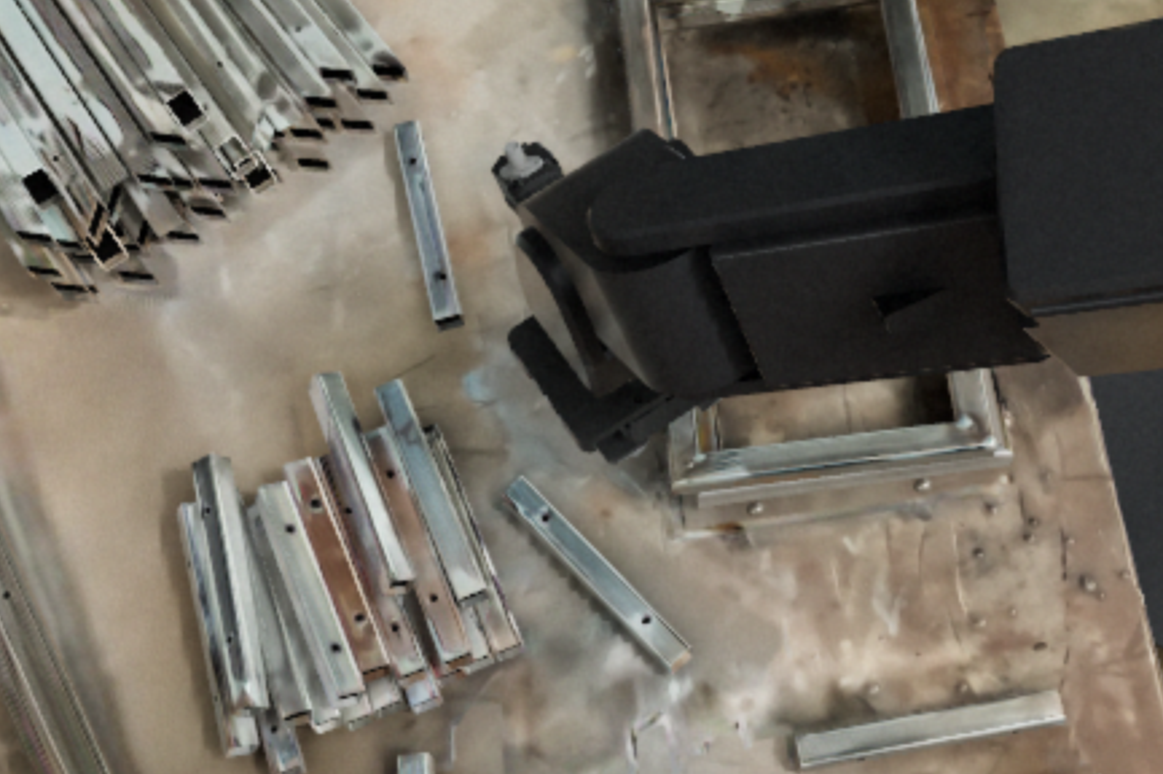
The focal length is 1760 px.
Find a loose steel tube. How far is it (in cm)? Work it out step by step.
Position in the image: (608, 589)
Edges: (508, 486), (684, 663)
Span in pixels = sqrt((684 - 508)^2 + (663 - 486)^2) = 250 px
Physical span: about 12.9 cm
Depth = focal length * physical span / span in pixels = 1760 * 12.9 / 250 = 90.8 cm
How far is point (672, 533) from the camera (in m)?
0.892
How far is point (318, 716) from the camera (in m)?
0.855
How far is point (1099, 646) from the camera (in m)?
0.847
